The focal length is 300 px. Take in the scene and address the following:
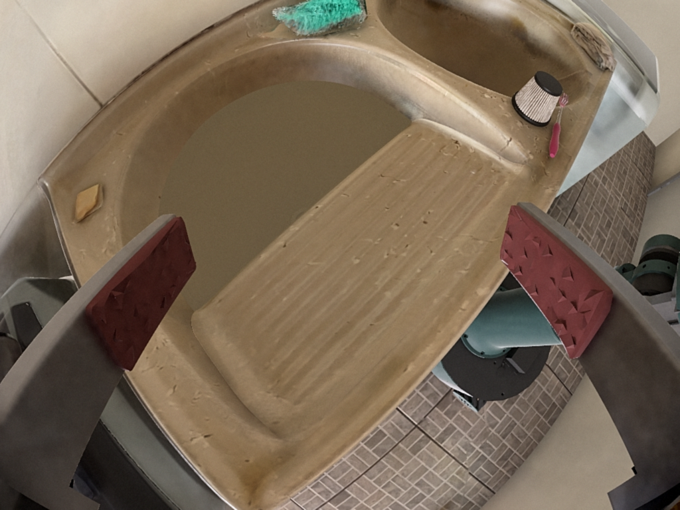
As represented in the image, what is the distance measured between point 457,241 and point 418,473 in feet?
3.836

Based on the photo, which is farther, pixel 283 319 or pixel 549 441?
pixel 549 441

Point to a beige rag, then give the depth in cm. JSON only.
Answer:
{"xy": [586, 36], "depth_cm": 39.8}

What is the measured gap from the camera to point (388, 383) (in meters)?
0.256

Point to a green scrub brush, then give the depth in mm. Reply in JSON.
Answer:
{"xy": [311, 10], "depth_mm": 360}

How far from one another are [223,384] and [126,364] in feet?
0.947

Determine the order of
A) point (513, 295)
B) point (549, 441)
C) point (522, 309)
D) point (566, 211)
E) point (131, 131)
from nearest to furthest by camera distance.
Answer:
point (131, 131) < point (522, 309) < point (513, 295) < point (549, 441) < point (566, 211)

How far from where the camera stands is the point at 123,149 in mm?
341

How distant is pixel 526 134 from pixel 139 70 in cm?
57.7

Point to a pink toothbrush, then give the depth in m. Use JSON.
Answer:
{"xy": [562, 98], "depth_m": 0.353}

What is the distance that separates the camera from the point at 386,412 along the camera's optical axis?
23.8 centimetres

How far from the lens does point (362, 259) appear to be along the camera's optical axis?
34.3cm

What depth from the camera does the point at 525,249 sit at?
6.3 centimetres

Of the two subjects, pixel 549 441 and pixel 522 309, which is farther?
pixel 549 441

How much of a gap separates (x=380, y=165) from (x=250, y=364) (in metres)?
0.308

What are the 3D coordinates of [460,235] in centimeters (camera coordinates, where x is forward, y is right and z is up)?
(32.5, 13.9, 2.3)

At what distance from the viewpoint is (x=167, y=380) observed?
0.256 meters

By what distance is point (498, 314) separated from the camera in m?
0.716

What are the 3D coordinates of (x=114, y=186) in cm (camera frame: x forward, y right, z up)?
(32.3, -31.1, 9.4)

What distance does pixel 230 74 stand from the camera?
1.363 ft
